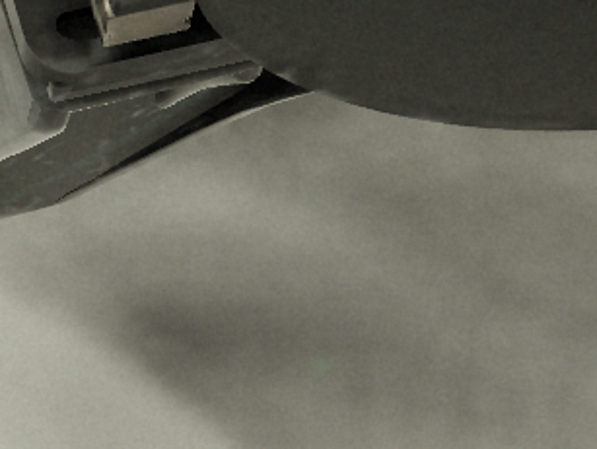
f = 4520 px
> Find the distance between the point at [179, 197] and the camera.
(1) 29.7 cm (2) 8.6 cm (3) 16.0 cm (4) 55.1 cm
4
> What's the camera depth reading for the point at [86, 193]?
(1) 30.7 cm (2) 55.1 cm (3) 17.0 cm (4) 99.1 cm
2
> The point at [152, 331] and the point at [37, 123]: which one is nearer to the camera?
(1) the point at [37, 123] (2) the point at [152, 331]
1
